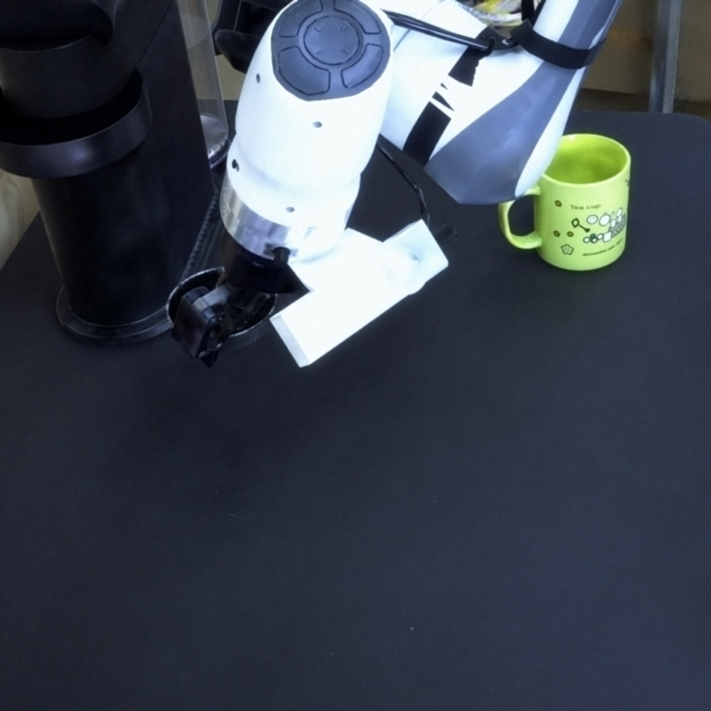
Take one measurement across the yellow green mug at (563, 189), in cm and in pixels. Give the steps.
True size ≈ 12.1 cm
Opposite edges: (559, 267), (567, 135)
Size in the image = √((567 - 559)² + (267 - 135)²) = 132 px
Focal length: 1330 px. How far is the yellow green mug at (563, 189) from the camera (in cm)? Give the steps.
Depth = focal length · true size / size in the image = 1330 · 12.1 / 132 = 121.9 cm
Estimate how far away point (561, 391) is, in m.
1.105
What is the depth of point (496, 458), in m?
1.055
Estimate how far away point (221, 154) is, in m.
1.387
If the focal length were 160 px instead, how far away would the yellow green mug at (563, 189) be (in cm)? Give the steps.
Depth = focal length · true size / size in the image = 160 · 12.1 / 132 = 14.7 cm
